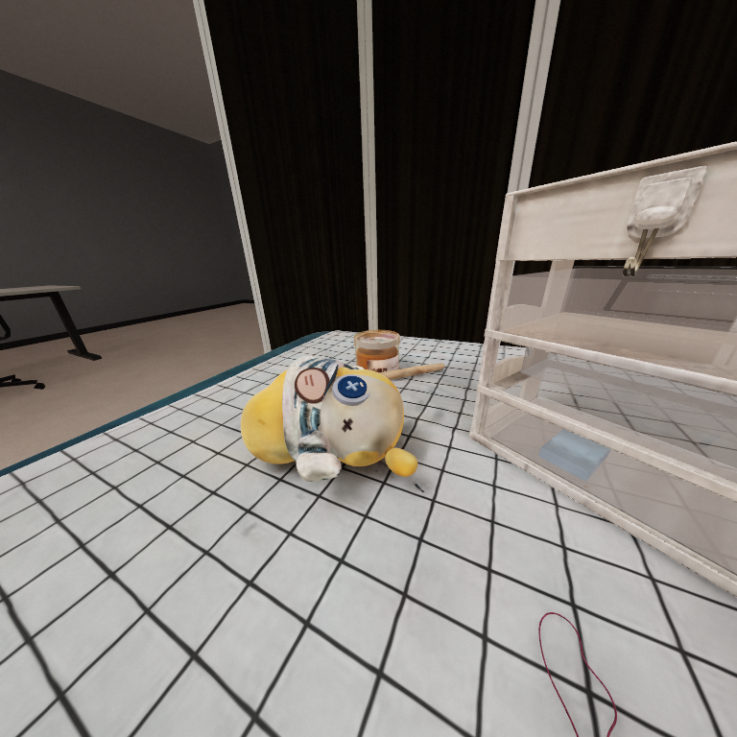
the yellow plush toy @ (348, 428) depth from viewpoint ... 22.5cm
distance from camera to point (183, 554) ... 19.5cm
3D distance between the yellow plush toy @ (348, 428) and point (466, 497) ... 12.2cm
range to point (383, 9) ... 85.4cm
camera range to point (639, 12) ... 58.4cm
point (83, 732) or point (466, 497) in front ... point (83, 732)
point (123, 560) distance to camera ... 19.2cm
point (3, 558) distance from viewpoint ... 19.7cm
